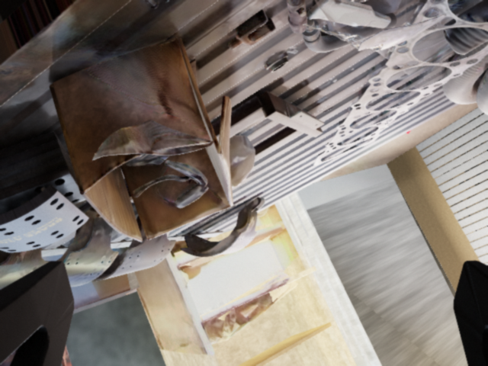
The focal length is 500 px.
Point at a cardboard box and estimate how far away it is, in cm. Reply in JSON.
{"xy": [125, 119], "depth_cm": 63.2}
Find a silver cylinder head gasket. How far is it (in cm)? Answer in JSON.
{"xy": [455, 69], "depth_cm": 112.8}
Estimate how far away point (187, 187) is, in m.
0.971
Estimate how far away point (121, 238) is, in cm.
161.2
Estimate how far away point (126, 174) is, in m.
1.008
